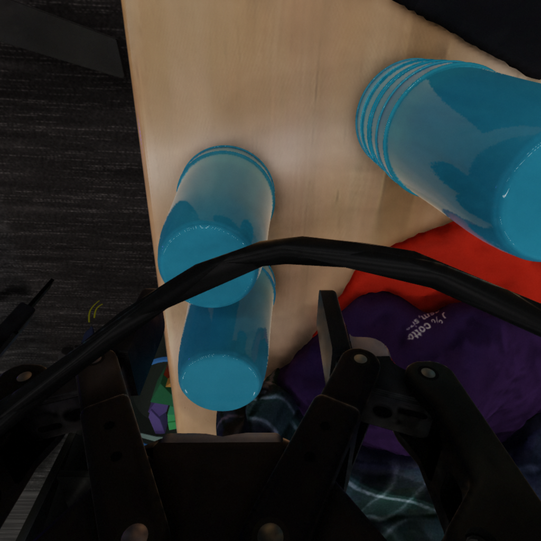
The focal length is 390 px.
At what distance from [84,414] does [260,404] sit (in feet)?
0.894

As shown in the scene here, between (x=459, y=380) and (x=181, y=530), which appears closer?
(x=181, y=530)

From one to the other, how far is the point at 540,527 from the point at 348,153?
251 millimetres

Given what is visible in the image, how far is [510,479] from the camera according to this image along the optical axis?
0.085 m

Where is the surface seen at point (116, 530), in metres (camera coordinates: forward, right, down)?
(0.073, -0.029, 0.048)

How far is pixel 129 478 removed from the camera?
0.266 feet

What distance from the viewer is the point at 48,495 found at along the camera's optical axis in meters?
1.411

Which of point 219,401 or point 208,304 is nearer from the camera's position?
point 208,304

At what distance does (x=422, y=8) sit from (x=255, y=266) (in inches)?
9.64

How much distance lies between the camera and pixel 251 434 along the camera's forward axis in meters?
0.099

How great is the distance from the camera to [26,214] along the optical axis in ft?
4.498

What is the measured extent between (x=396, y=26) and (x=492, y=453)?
0.255m

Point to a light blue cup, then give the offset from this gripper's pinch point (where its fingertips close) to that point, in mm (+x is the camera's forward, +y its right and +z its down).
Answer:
(365, 94), offset (95, 77, -132)

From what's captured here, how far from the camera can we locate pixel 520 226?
0.133 m

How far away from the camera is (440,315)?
0.303 m

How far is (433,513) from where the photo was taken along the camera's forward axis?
30.9cm

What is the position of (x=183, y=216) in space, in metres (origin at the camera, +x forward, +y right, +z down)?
(0.194, -0.043, -0.027)
